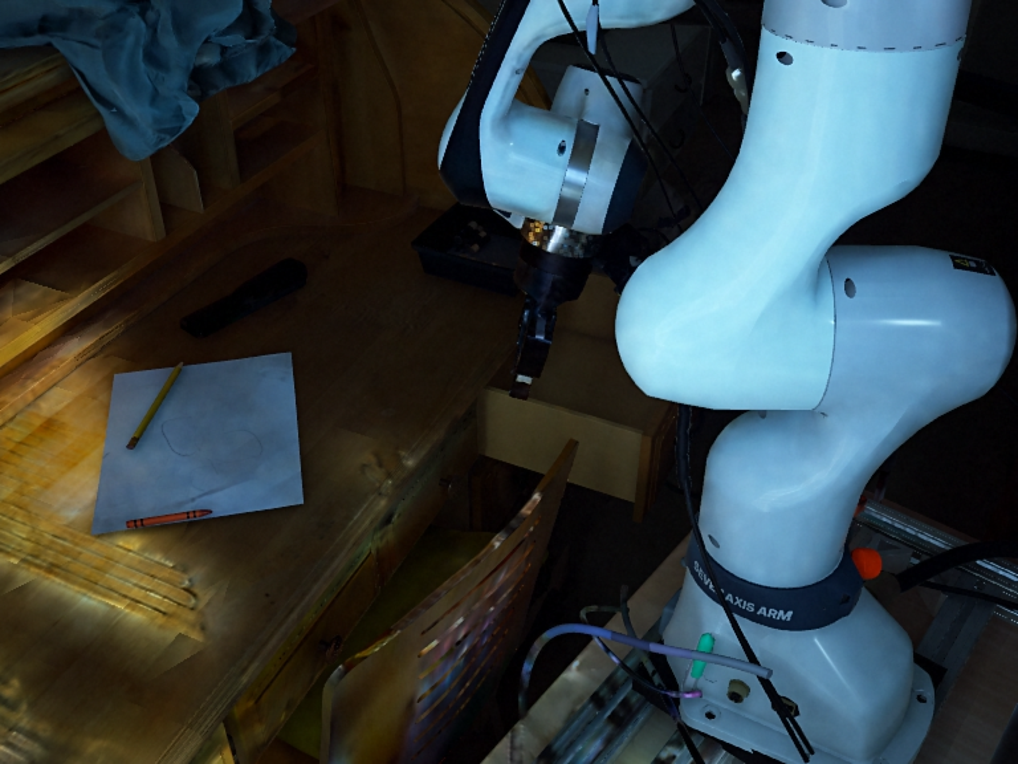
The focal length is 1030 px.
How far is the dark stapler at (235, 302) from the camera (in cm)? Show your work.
Actual span: about 18.8 cm
Opposite edges: (184, 330), (305, 266)
Span in the image = sqrt((305 - 184)^2 + (330 - 266)^2) = 137 px
Distance = focal length * actual span / span in the image = 1030 * 18.8 / 137 = 141.3 cm
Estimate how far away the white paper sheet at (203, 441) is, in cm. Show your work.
Actual span: about 21.5 cm
Opposite edges: (103, 454), (298, 429)
Span in the image = sqrt((298 - 103)^2 + (454 - 429)^2) = 197 px
Distance = focal length * actual span / span in the image = 1030 * 21.5 / 197 = 112.4 cm
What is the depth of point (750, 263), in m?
0.61
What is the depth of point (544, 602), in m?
1.98
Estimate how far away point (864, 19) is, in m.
0.53
